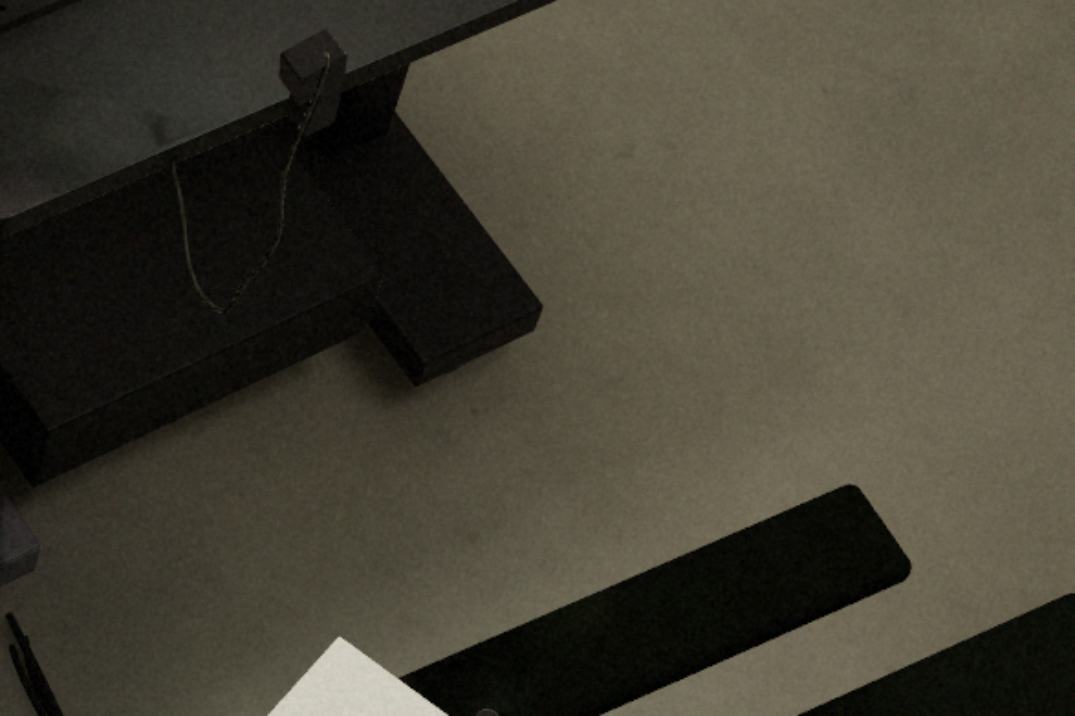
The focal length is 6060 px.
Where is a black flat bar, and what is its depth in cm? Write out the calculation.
Pixel: (762, 581)
Edge pixels: (634, 575), (679, 679)
Apparent size = √((679 − 634)² + (679 − 575)²) = 113 px
Real size ≈ 8.5 cm
Distance from the camera = focal length × real size ÷ apparent size = 6060 × 8.5 ÷ 113 = 455.8 cm
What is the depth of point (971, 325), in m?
5.36
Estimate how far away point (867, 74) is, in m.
5.51
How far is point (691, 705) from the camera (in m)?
5.08
